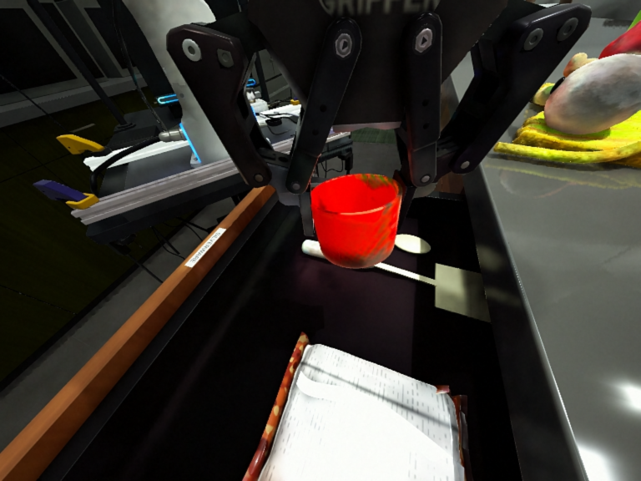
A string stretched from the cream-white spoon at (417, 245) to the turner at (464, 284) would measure 0.081 metres.
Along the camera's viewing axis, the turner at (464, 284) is 0.270 metres out.
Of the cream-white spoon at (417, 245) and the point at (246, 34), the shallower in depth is the point at (246, 34).
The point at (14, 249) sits 0.851 metres from the camera.
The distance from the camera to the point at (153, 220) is 0.381 metres.
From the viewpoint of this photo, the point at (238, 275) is 0.290 metres away.
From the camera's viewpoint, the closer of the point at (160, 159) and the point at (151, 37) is the point at (151, 37).
